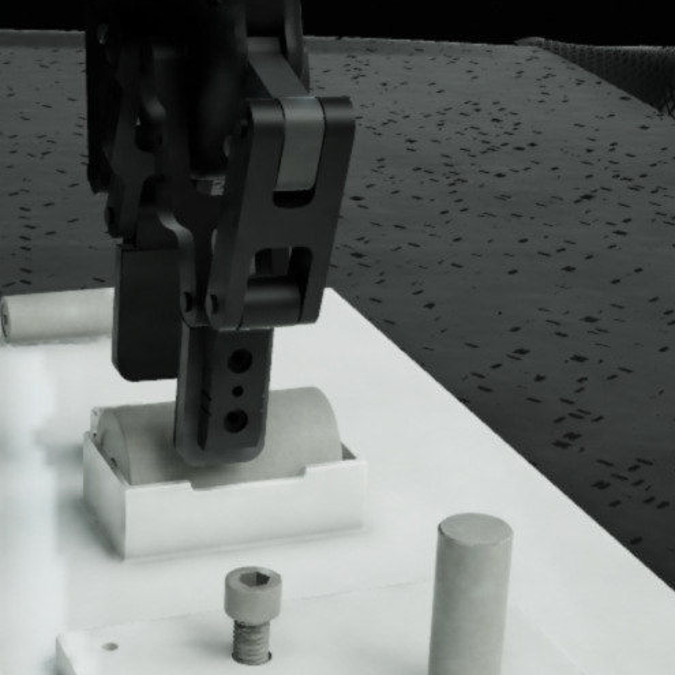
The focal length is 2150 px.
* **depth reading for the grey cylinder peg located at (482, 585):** 45.3 cm
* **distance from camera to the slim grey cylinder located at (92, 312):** 68.1 cm
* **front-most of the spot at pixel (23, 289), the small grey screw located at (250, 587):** The small grey screw located at (250, 587)
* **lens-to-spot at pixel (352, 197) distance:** 86.8 cm
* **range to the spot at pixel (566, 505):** 58.7 cm
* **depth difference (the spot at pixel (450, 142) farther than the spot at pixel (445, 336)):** 22.8 cm
